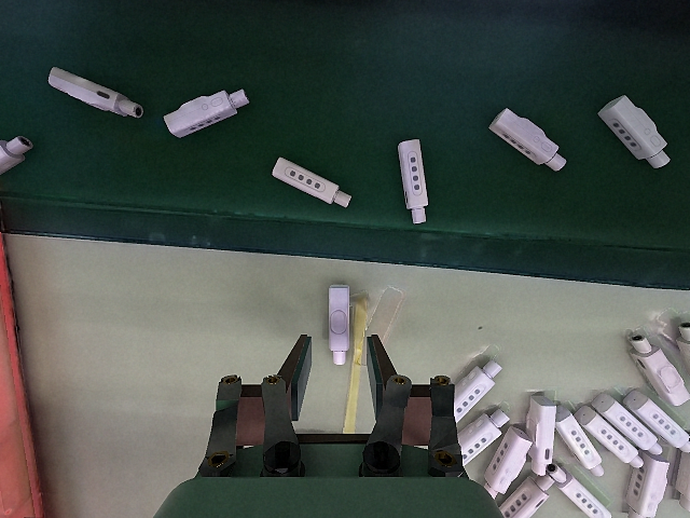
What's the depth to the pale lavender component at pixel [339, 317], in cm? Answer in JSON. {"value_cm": 20.5}
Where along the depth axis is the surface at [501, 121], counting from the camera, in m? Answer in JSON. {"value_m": 0.199}
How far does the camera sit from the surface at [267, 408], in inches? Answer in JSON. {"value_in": 4.3}
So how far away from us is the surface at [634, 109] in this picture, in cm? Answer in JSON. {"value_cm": 19.8}
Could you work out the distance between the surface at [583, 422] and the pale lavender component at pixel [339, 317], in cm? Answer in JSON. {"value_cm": 19.7}
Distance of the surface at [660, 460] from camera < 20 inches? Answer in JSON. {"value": true}
